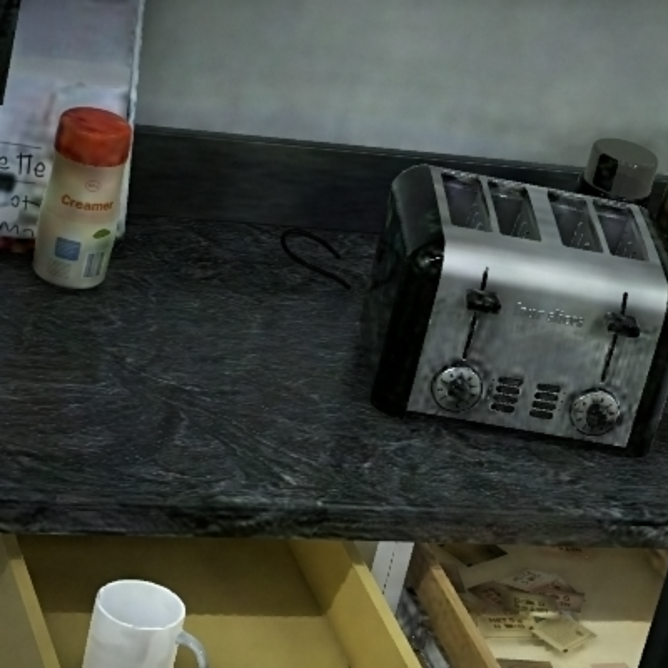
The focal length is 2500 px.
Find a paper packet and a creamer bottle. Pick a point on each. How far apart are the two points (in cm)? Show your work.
Paper packet: pixel (526, 576), depth: about 253.3 cm
Creamer bottle: pixel (60, 239), depth: about 249.5 cm
Offset in the image plane: about 57.7 cm
Depth offset = 253.3 - 249.5 = 3.8 cm
Distance = sqrt(offset in the image plane^2 + depth offset^2) = sqrt(57.7^2 + 3.8^2) = 57.8 cm
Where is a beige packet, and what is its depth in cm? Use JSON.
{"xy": [498, 622], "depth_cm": 244.6}
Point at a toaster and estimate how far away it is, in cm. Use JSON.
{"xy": [595, 329], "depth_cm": 242.6}
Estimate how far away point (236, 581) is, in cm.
239.6
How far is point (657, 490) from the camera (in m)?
2.451
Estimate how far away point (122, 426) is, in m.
2.296
